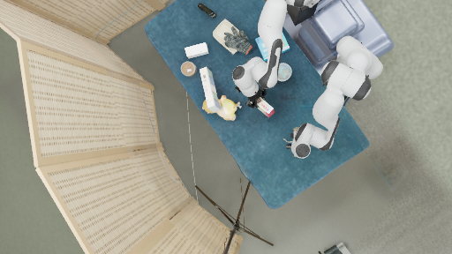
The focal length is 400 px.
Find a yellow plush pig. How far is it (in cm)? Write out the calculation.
Location: (230, 106)
Opposite edges: (223, 117), (230, 100)
Apparent size = sqrt((230 - 223)**2 + (117 - 100)**2) = 18 px
Actual size ~ 10.6 cm
Distance = focal length * actual size / apparent size = 400 * 10.6 / 18 = 235.6 cm
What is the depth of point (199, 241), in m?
2.474
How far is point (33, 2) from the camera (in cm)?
221.3
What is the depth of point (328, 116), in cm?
176.4
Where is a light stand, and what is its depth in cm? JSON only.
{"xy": [236, 225], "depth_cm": 272.1}
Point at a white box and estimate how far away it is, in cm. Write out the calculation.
Location: (202, 49)
Opposite edges: (186, 53), (207, 47)
Apparent size = sqrt((207 - 186)**2 + (53 - 47)**2) = 22 px
Actual size ~ 12.8 cm
Distance = focal length * actual size / apparent size = 400 * 12.8 / 22 = 232.7 cm
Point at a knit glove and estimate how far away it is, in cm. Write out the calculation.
Location: (238, 44)
Opposite edges: (224, 34), (252, 45)
Apparent size = sqrt((252 - 224)**2 + (45 - 34)**2) = 30 px
Actual size ~ 17.5 cm
Distance = focal length * actual size / apparent size = 400 * 17.5 / 30 = 233.3 cm
